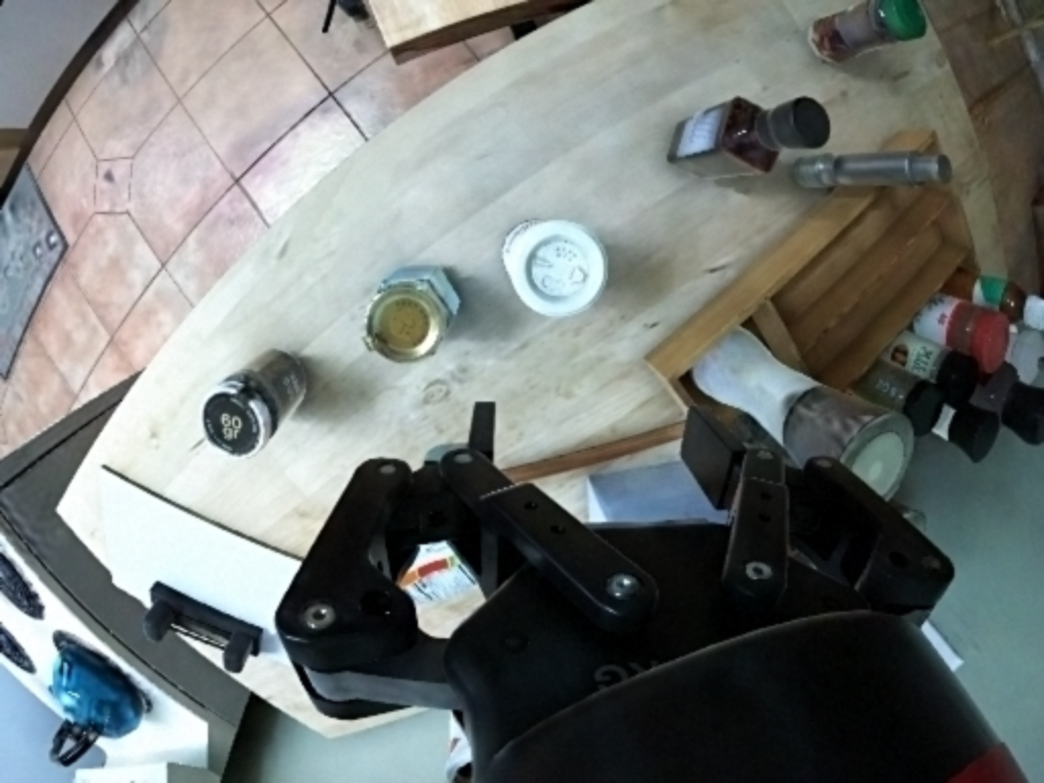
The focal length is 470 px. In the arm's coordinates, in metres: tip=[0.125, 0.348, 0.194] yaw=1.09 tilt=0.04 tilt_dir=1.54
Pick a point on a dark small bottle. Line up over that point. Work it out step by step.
Dark small bottle: at (737, 149)
Where the gripper would land: (533, 314)
Offset right in the image ≈ 0.103 m
Offset up in the image ≈ 0.125 m
Image right, in the arm's axes = (cos(yaw), sin(yaw)) = (cos(1.09), sin(1.09)) = (0.462, 0.887)
Image up, in the arm's axes = (-sin(yaw), cos(yaw)) = (-0.887, 0.462)
Move = offset right × image right + offset up × image up = 0.103 × (0.462, 0.887) + 0.125 × (-0.887, 0.462) = (-0.063, 0.149) m
Target = tip + move = (0.125, 0.348) + (-0.063, 0.149) = (0.062, 0.497) m
Distance to move = √((-0.063)² + 0.149²) = 0.162 m
Lined up before moving (within 0.02 m)? 0.162 ≥ 0.02, so no
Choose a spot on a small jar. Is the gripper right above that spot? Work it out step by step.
Small jar: at (286, 388)
Where the gripper would land: (533, 314)
Offset right in the image ≈ -0.182 m
Offset up in the image ≈ -0.045 m
Image right, in the arm's axes = (cos(yaw), sin(yaw)) = (cos(1.09), sin(1.09)) = (0.462, 0.887)
Image up, in the arm's axes = (-sin(yaw), cos(yaw)) = (-0.887, 0.462)
Move = offset right × image right + offset up × image up = -0.182 × (0.462, 0.887) + (-0.045) × (-0.887, 0.462) = (-0.044, -0.182) m
Target = tip + move = (0.125, 0.348) + (-0.044, -0.182) = (0.081, 0.166) m
Distance to move = √((-0.044)² + (-0.182)²) = 0.187 m
Lined up (within 0.02 m)? 0.187 ≥ 0.02, so no
